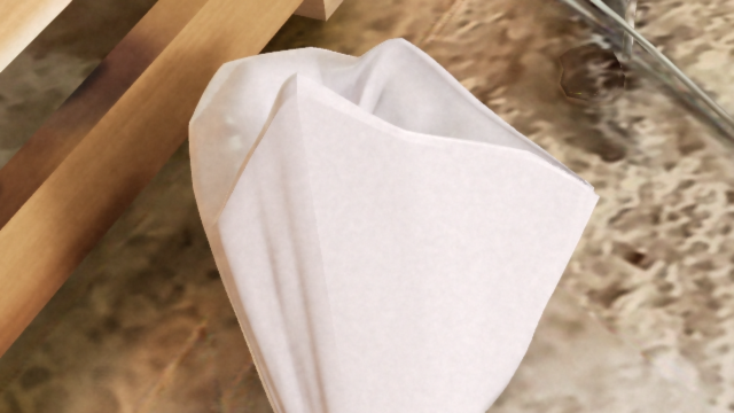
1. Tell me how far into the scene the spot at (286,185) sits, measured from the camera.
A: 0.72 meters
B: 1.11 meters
A
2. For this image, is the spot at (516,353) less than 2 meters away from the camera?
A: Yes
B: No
A
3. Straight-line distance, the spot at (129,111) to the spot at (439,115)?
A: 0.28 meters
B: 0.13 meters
B
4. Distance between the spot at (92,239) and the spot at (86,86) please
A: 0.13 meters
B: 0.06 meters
B
